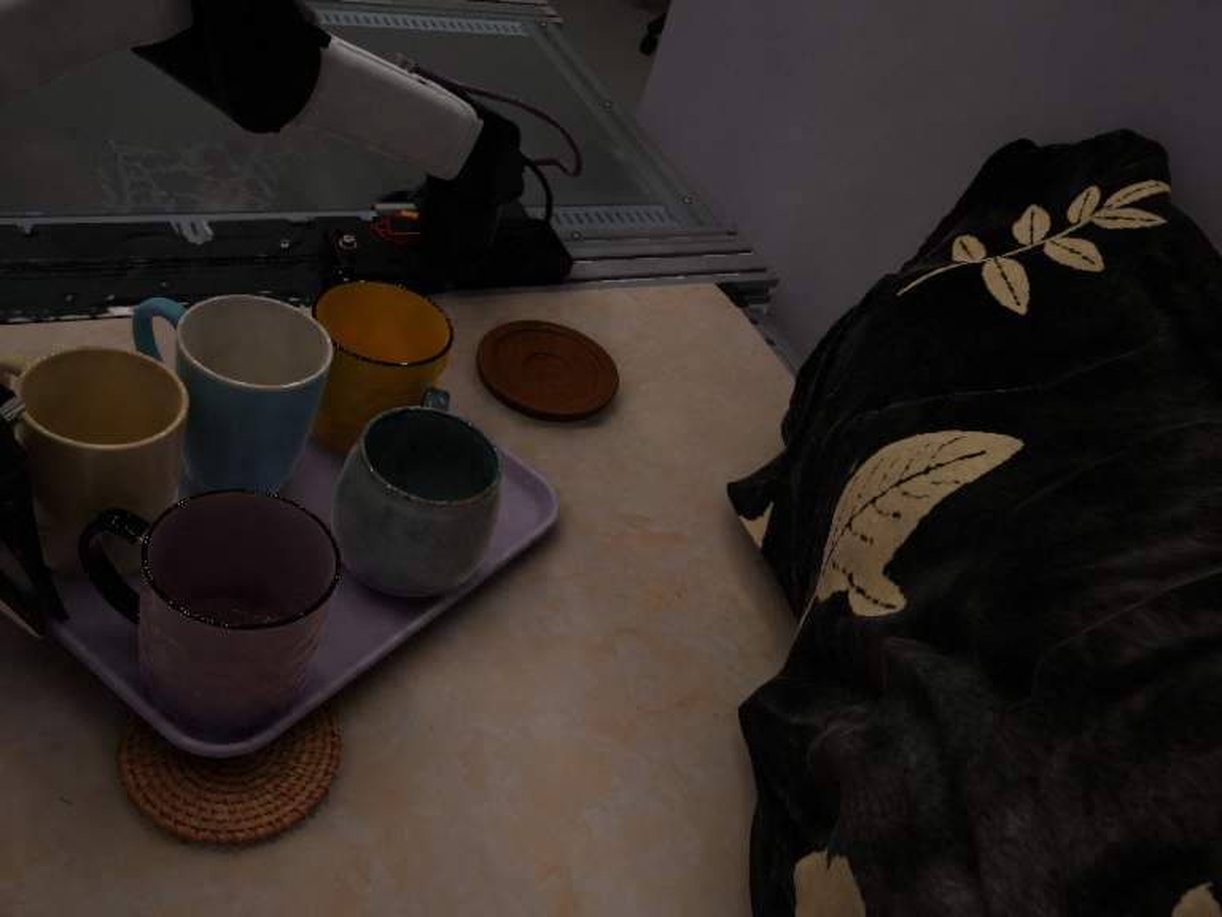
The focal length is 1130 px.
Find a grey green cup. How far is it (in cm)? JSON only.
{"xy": [422, 522], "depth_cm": 61.0}
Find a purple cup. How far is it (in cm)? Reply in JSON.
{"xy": [215, 613], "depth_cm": 60.6}
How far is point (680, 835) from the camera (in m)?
0.612
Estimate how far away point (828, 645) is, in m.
0.574
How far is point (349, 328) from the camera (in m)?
0.758
